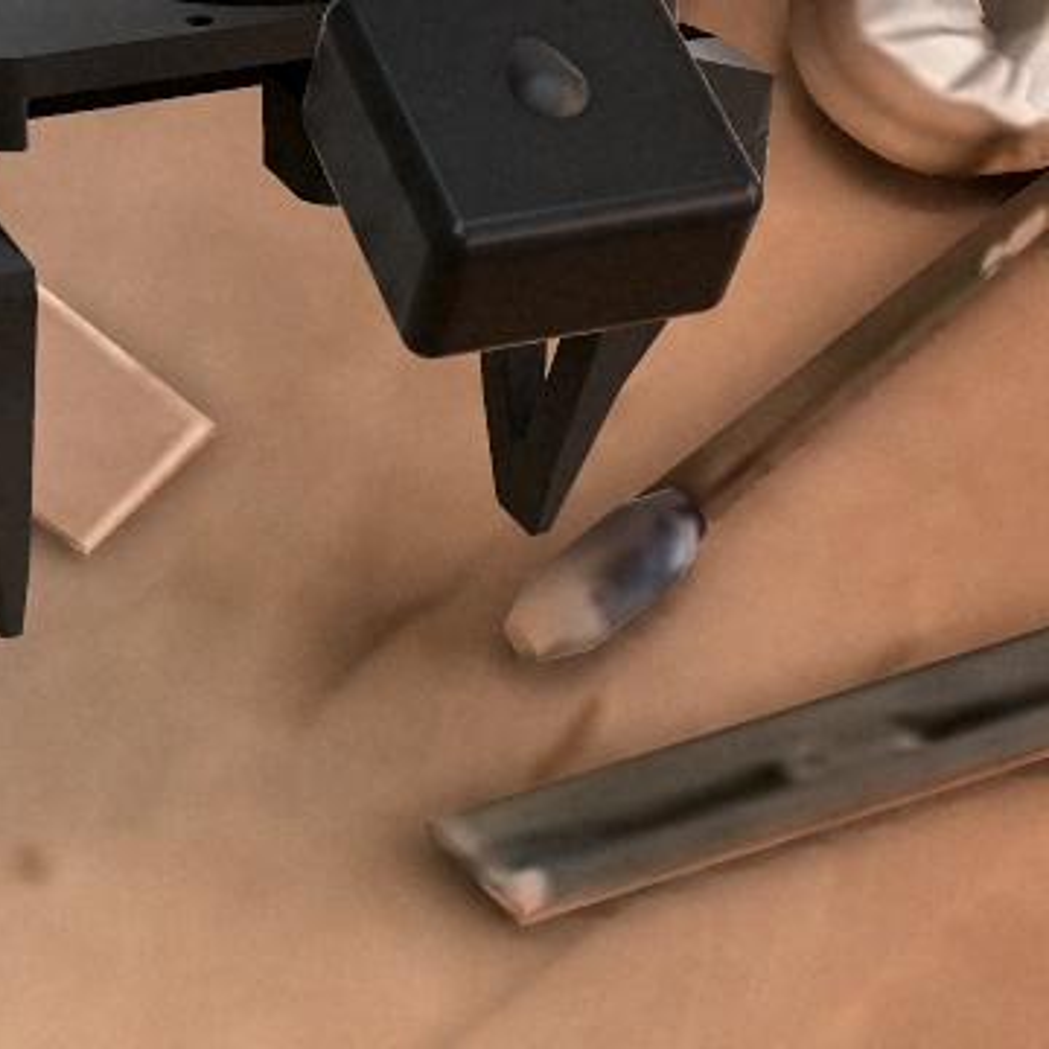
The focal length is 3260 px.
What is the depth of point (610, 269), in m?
0.37
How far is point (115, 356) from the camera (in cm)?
62.6
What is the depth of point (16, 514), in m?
0.47
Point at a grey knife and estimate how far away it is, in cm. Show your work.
Position in the image: (525, 852)
Edge pixels: (735, 725), (773, 844)
Span in the image = sqrt((773 - 735)^2 + (844 - 725)^2) = 125 px
Actual span: about 2.2 cm
Depth = focal length * actual span / span in the image = 3260 * 2.2 / 125 = 57.4 cm
